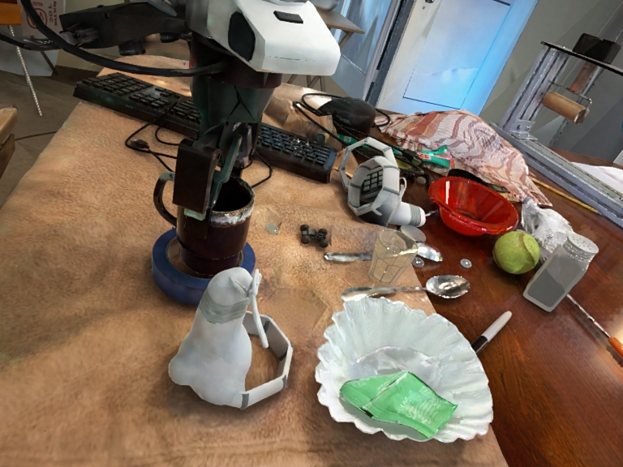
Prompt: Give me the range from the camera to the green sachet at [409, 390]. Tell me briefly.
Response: Its depth is about 15.6 in.

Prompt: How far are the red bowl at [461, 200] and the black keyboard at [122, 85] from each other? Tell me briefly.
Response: Straight line: 24.8 in.

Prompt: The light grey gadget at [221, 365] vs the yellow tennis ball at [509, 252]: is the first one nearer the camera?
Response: yes

